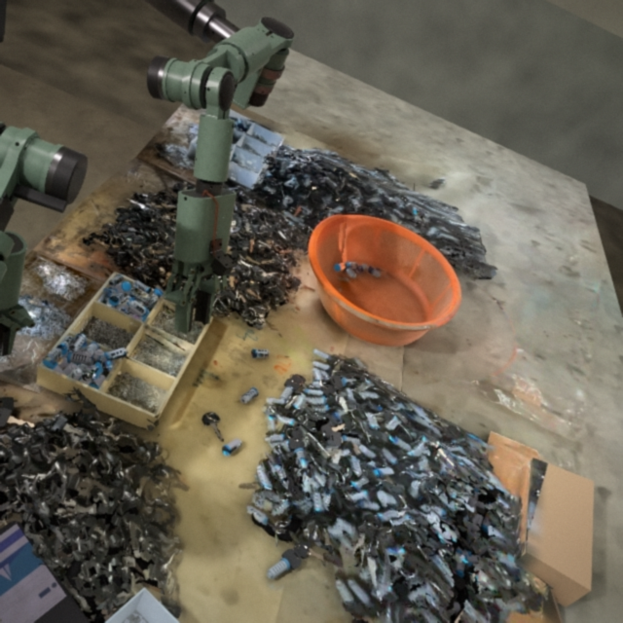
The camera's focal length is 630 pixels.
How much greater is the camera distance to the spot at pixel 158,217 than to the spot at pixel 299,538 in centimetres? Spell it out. thirty-seven centimetres
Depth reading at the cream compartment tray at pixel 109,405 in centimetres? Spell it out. ninety-two centimetres
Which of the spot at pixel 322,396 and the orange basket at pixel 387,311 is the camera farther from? the orange basket at pixel 387,311
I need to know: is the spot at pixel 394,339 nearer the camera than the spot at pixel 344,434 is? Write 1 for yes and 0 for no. 0
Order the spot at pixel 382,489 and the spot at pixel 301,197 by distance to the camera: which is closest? the spot at pixel 382,489
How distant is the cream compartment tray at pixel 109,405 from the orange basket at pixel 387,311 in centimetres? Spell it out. sixty-four centimetres
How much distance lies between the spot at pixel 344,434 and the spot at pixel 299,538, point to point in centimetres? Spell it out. twenty centimetres
